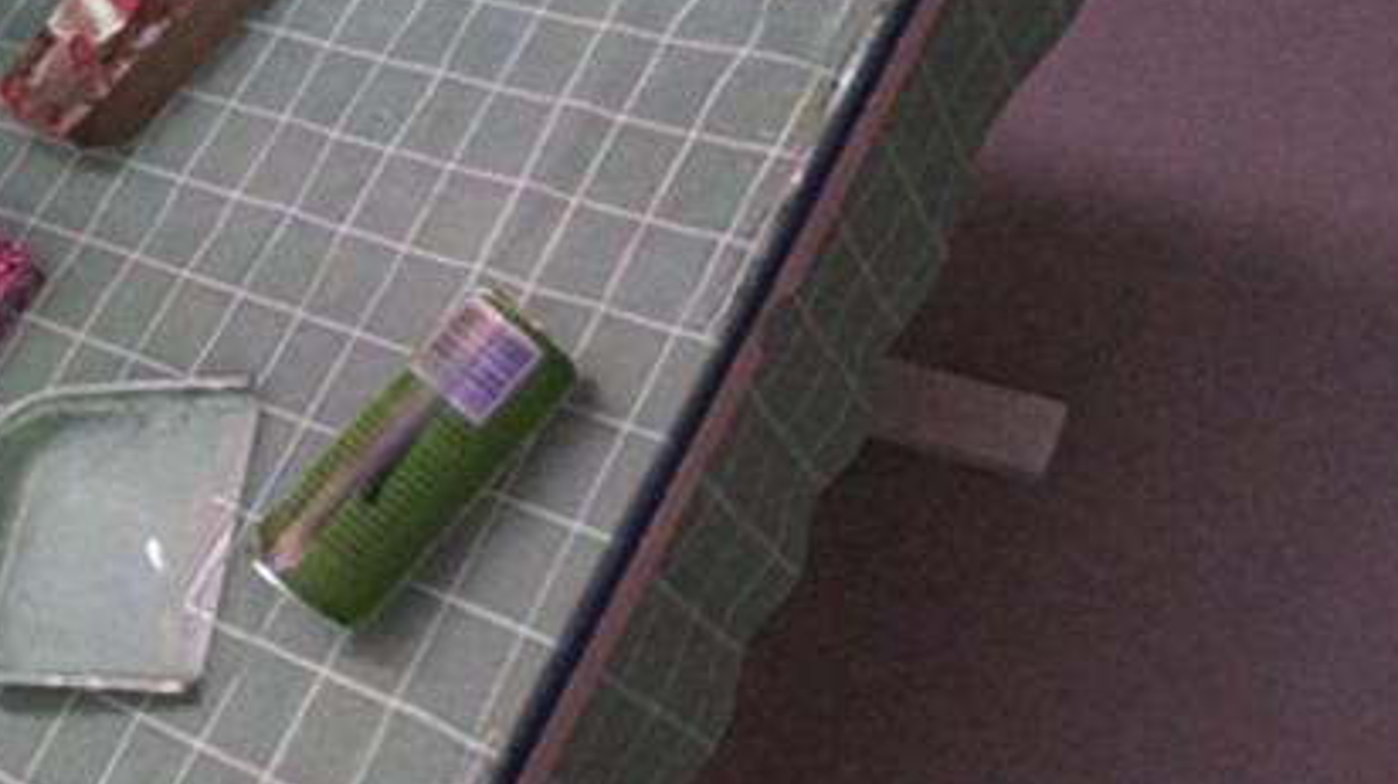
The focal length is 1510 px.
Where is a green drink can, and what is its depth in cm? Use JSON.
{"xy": [452, 432], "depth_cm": 59.4}
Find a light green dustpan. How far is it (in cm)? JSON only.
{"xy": [59, 507], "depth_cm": 70.0}
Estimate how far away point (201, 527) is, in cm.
67.0
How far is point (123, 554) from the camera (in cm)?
67.6
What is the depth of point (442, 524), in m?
0.606
